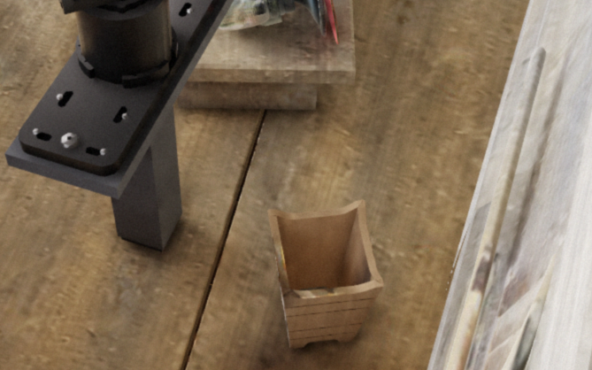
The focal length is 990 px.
pixel x=449, y=125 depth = 0.932 m.
pixel x=416, y=273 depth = 0.837 m.
pixel x=165, y=100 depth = 0.674 m.
pixel x=398, y=140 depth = 0.919 m.
pixel x=280, y=329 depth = 0.801 m.
pixel x=55, y=324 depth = 0.796 m.
pixel x=398, y=140 to pixel x=121, y=300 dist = 0.296 m.
pixel x=121, y=300 distance to camera = 0.811 m.
